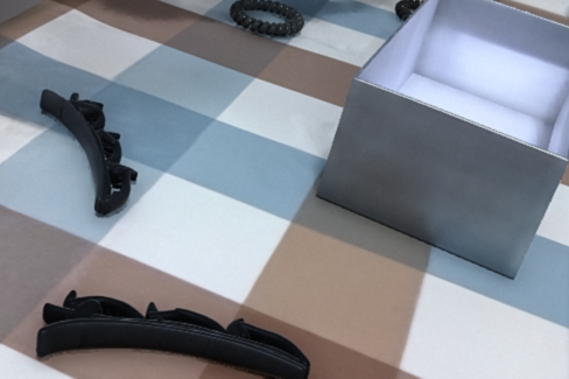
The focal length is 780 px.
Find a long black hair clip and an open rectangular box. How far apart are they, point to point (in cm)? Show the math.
Long black hair clip: at (241, 345), depth ≈ 27.2 cm
Open rectangular box: at (448, 91), depth ≈ 51.3 cm
Offset in the image plane ≈ 17.8 cm
Depth offset = 51.3 − 27.2 = 24.1 cm
Total distance = √(offset in the image plane² + depth offset²) = √(17.8² + 24.1²) = 30.0 cm
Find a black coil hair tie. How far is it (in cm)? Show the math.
Position in the image: (234, 12)
Edges: (229, 11), (304, 23)
Size in the image = √((304 − 229)² + (23 − 11)²) = 76 px
Physical size ≈ 5.3 cm
Distance from the camera = focal length × physical size ÷ size in the image = 780 × 5.3 ÷ 76 = 54.4 cm
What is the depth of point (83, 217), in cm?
33.3
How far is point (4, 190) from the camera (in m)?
0.338
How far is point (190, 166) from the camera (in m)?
0.383
